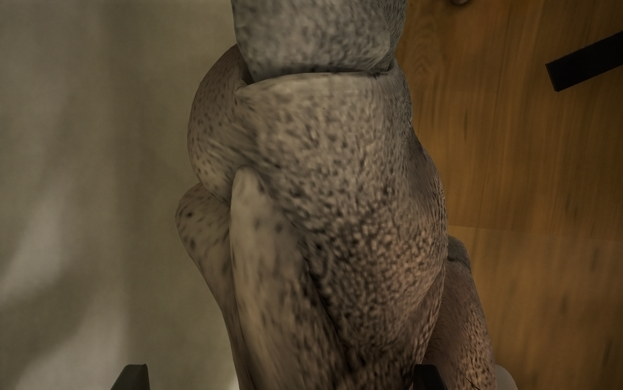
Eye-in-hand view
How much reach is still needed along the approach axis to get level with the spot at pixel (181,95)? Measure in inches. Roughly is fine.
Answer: 4in
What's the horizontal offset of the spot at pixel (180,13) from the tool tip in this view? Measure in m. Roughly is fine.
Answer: left 0.05m
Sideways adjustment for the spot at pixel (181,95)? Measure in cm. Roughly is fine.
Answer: left 6cm
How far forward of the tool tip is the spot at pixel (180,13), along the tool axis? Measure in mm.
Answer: 96mm
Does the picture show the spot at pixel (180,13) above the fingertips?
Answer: yes
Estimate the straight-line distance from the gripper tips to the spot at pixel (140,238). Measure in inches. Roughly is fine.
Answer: 3in
